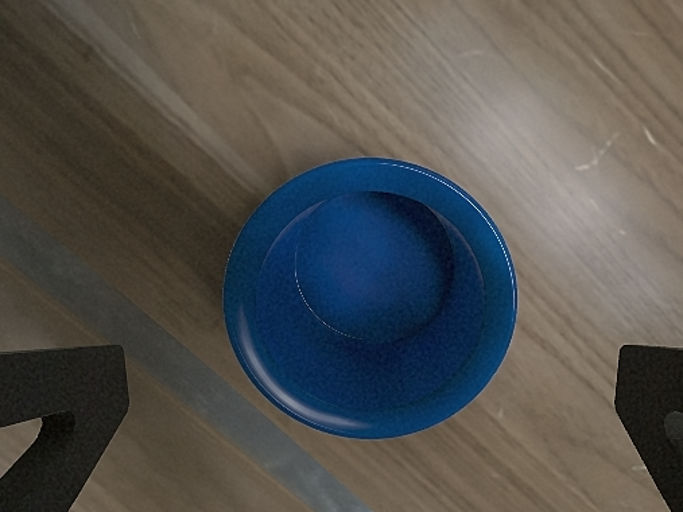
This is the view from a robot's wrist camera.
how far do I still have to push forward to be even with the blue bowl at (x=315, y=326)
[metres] 0.07m
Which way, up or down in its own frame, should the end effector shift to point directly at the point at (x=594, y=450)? down
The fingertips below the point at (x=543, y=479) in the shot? no
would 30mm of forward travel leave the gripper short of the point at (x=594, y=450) yes
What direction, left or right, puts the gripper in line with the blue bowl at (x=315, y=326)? left
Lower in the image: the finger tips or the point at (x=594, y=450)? the point at (x=594, y=450)
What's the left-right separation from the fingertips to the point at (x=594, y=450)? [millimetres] 92mm to the right
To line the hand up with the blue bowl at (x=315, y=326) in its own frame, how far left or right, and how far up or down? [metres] 0.02m to the left, 0.02m down
